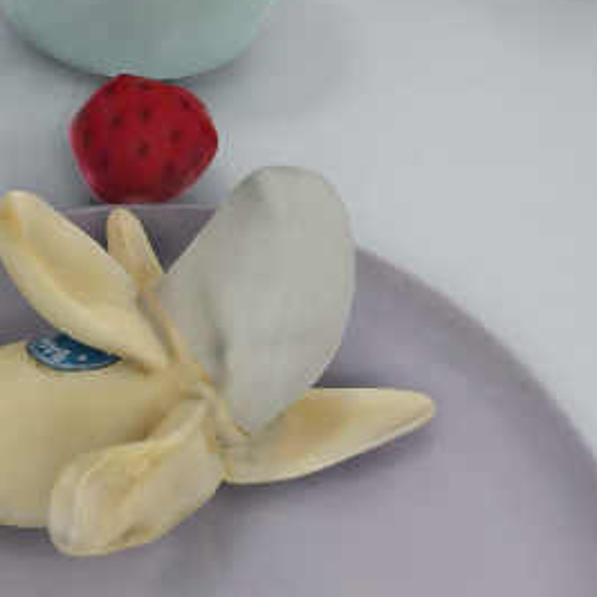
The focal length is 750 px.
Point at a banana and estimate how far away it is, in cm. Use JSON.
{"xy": [216, 335], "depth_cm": 15.5}
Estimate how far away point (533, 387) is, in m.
0.223
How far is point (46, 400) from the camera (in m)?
0.150
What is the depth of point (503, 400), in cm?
22.8
